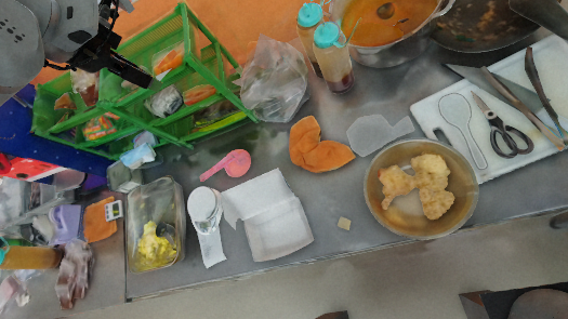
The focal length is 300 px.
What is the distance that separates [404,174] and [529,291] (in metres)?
0.330

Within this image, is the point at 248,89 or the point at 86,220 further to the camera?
the point at 86,220

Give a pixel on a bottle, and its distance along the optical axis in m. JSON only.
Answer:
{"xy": [42, 258], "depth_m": 1.092}

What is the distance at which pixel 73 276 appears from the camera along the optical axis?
3.527 ft

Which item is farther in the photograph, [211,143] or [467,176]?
[211,143]

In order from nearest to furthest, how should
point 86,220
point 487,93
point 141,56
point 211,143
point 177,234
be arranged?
point 487,93 < point 141,56 < point 177,234 < point 211,143 < point 86,220

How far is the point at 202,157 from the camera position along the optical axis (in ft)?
3.470

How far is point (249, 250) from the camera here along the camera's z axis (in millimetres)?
887

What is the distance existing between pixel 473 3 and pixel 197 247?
103.4cm

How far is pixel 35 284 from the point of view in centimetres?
116.9

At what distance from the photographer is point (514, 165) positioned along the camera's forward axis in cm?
71.5

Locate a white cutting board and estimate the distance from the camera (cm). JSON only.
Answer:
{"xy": [431, 120], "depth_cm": 81.0}

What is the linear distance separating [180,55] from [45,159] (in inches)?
23.48

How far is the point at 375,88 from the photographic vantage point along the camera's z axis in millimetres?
908

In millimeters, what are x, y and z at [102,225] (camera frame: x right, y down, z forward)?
(-703, 255, 1119)

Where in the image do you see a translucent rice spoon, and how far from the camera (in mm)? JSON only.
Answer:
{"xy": [457, 115], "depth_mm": 789}

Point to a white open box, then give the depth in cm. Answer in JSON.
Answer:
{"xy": [291, 231], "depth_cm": 85.4}

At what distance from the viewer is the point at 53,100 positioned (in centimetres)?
95.5

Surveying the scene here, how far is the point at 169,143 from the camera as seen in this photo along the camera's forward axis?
42.04 inches

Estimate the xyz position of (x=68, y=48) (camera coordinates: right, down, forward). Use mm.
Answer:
(-334, -172, 451)

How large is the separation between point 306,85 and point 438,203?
1.549 ft
